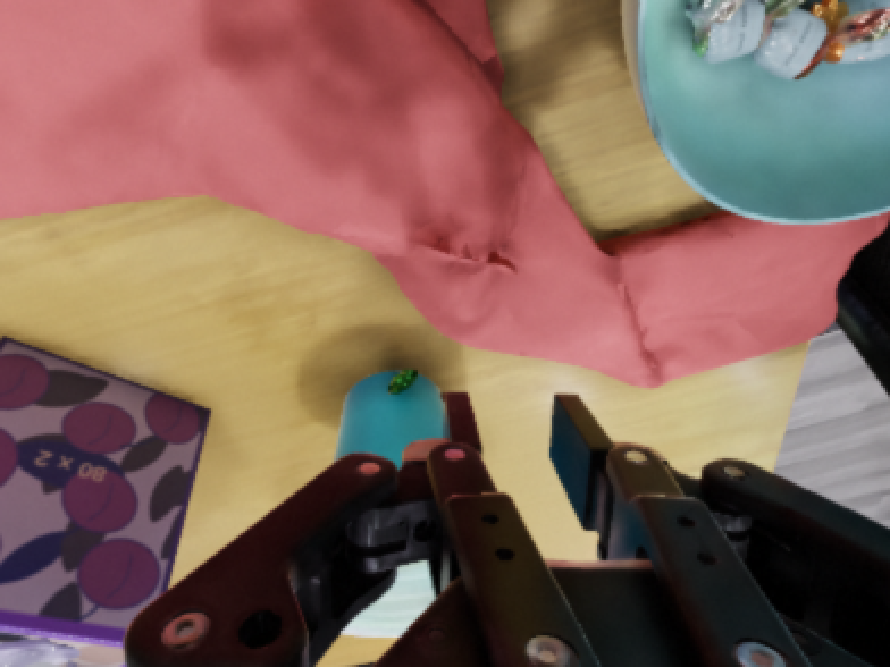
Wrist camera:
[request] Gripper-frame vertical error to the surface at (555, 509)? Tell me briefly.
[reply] Shift 19.2cm down.
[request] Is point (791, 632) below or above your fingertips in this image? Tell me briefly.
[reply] Point (791, 632) appears below the fingertips in the image.
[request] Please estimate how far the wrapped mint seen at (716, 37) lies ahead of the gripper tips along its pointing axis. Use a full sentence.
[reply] Moving straight along its axis, the tool tip reaches the level of the wrapped mint seen at (716, 37) after 6.2cm.
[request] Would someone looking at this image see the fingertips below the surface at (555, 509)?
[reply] No.
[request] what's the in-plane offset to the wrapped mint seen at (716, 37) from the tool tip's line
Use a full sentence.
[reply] To line the gripper up with the wrapped mint seen at (716, 37), it should move 8.1cm to the right and 12.1cm up.
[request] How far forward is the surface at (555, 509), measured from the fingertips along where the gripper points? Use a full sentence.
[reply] The forward offset of the surface at (555, 509) from the gripper's fingertips along the gripper's pointing direction is 24.6cm.
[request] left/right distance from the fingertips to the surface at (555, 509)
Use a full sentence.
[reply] The side offset from the fingertips to the surface at (555, 509) works out to 8.5cm to the right.
